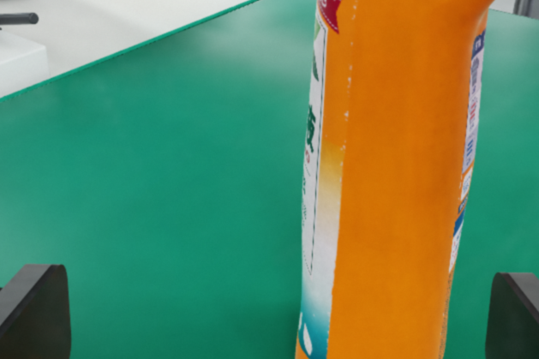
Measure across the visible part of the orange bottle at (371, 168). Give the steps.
Actual span ≈ 6.6 cm
Endpoints: (303, 165), (471, 174)
Apparent span = √((471 - 303)² + (174 - 165)²) = 168 px
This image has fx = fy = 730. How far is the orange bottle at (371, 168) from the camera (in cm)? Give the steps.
Distance from the camera = focal length · actual span / apparent span = 730 · 6.6 / 168 = 28.7 cm
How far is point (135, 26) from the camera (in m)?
0.836
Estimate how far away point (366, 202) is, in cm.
27.0
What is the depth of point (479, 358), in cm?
38.2
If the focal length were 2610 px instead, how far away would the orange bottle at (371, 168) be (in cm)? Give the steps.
Distance from the camera = focal length · actual span / apparent span = 2610 · 6.6 / 168 = 102.5 cm
